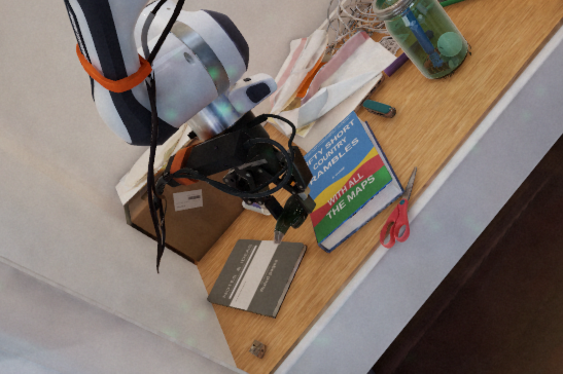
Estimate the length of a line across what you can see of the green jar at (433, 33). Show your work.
True size ≈ 9.3 cm
Edges: (407, 55), (451, 19)
Apparent size = √((451 − 407)² + (55 − 19)²) = 57 px
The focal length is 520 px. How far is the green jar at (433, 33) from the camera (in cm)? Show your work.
Depth = focal length × true size / apparent size = 520 × 9.3 / 57 = 84.8 cm
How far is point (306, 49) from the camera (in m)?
1.21
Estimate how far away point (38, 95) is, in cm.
107.2
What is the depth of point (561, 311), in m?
1.30
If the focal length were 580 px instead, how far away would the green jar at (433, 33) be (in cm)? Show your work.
Depth = focal length × true size / apparent size = 580 × 9.3 / 57 = 94.6 cm
